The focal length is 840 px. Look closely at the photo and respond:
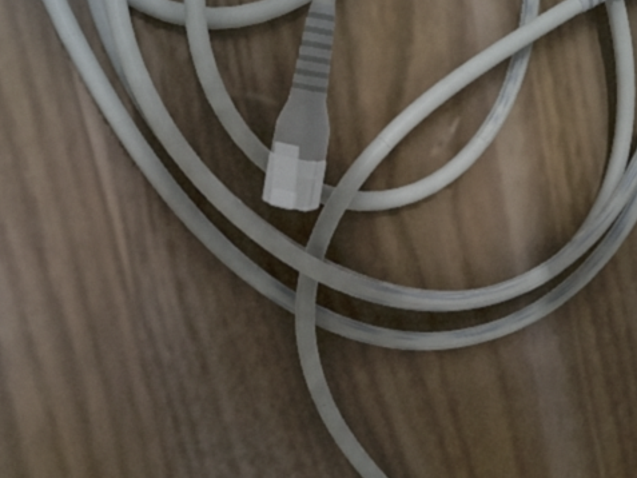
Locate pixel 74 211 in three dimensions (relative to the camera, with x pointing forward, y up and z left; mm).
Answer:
(197, 6, 56)

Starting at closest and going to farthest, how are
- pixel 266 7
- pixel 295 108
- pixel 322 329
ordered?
pixel 295 108 → pixel 266 7 → pixel 322 329

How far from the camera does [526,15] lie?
22.7cm

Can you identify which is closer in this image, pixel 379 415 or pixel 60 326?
pixel 60 326

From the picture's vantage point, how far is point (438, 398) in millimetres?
238

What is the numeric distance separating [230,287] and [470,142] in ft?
0.248

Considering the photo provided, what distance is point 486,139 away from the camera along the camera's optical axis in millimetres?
227

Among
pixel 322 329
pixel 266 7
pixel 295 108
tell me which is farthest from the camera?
pixel 322 329

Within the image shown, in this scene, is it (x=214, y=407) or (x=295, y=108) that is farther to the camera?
(x=214, y=407)

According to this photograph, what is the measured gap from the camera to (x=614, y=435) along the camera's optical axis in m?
0.263

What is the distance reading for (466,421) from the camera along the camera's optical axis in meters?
0.243

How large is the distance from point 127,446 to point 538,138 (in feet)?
0.456

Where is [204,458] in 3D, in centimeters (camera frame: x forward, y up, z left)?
(21.6, -5.6, 2.9)

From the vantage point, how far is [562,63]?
0.239 metres

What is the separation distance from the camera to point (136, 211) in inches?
7.94

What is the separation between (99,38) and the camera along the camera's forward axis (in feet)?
0.635

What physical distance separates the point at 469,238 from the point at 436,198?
0.052 ft

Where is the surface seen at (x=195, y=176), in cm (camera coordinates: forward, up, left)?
(19.0, 1.4, 2.8)

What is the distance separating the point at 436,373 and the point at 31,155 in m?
0.122

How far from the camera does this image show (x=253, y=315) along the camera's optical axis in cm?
21.6

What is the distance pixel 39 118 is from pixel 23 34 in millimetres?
19

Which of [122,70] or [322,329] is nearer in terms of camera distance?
[122,70]

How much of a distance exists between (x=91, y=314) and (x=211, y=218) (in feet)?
0.119
